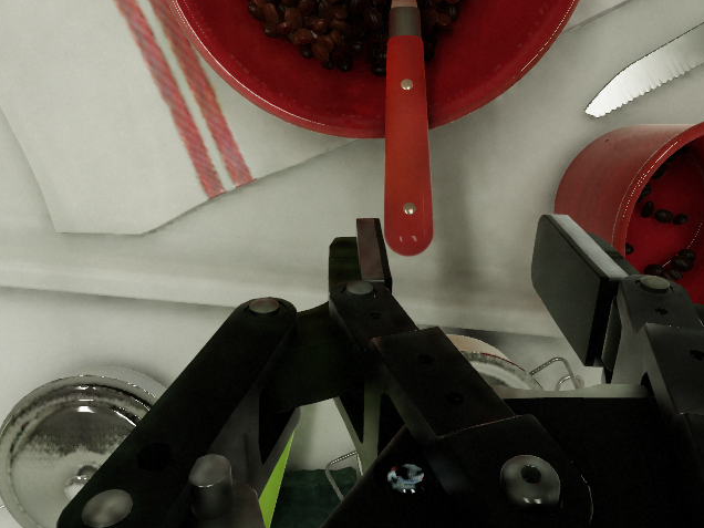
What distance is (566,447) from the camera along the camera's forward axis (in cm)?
8.6

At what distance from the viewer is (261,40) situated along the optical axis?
259mm

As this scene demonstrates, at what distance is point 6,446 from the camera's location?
299mm

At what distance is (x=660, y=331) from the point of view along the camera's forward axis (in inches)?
3.94

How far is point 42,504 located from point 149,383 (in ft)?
0.253

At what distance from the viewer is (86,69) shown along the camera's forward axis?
10.85 inches

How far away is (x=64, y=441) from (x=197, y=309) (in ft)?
0.291

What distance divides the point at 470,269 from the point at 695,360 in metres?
0.221

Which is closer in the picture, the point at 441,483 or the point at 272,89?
the point at 441,483

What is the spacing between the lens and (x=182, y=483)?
0.077 m

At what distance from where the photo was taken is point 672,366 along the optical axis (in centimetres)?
9.2

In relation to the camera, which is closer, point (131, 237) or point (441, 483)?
point (441, 483)

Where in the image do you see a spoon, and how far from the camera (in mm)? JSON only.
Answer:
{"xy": [417, 218], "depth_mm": 214}

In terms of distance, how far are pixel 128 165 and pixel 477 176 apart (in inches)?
6.63

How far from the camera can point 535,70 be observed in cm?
29.0

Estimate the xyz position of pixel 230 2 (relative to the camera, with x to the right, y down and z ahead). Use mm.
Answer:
(-50, -109, 250)

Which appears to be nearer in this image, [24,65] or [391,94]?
[391,94]

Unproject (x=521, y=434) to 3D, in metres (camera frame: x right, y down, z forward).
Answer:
(0.020, 0.020, 0.075)
